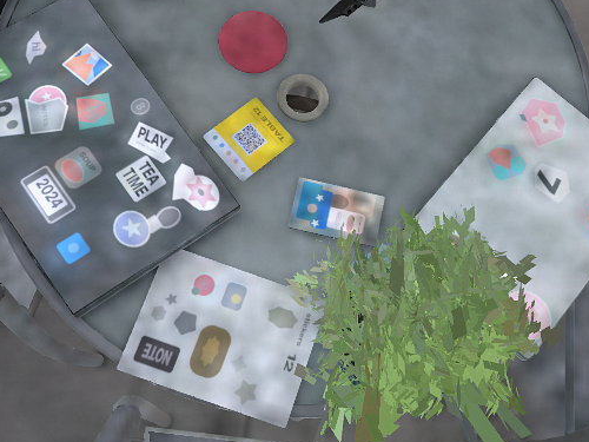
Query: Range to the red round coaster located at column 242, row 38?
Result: 107 cm
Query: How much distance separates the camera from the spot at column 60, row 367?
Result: 165 cm
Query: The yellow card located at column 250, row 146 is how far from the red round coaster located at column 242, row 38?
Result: 16 cm
